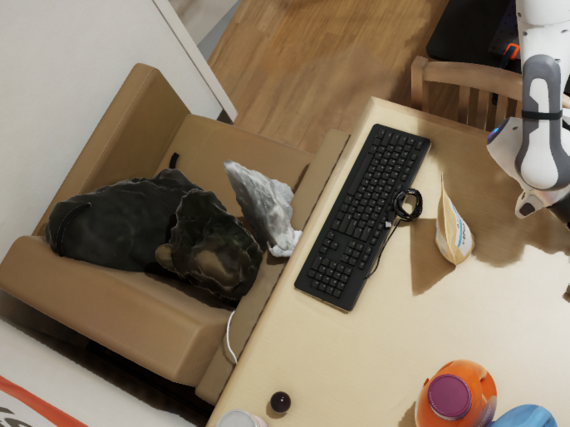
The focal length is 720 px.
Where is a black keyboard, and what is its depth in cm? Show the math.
Pixel: (336, 243)
Edges: (322, 299), (402, 131)
Apparent size = √((402 − 322)² + (299 − 131)²) = 186 px
True size ≈ 44.7 cm
Depth = focal length × true size ÷ apparent size = 720 × 44.7 ÷ 186 = 173.0 cm
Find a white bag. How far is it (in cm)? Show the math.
Pixel: (255, 192)
Edges: (244, 216), (292, 192)
Apparent size = √((292 − 244)² + (216 − 192)²) = 54 px
True size ≈ 14.1 cm
Depth = focal length × true size ÷ apparent size = 720 × 14.1 ÷ 54 = 188.0 cm
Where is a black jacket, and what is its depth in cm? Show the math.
Pixel: (221, 239)
Edges: (176, 223), (258, 270)
Apparent size = √((258 − 176)² + (270 − 223)²) = 95 px
True size ≈ 23.9 cm
Depth = focal length × true size ÷ apparent size = 720 × 23.9 ÷ 95 = 181.1 cm
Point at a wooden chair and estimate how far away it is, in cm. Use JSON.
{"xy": [425, 69], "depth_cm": 168.5}
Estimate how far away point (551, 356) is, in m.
1.451
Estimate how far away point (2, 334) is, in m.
1.609
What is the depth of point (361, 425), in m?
1.503
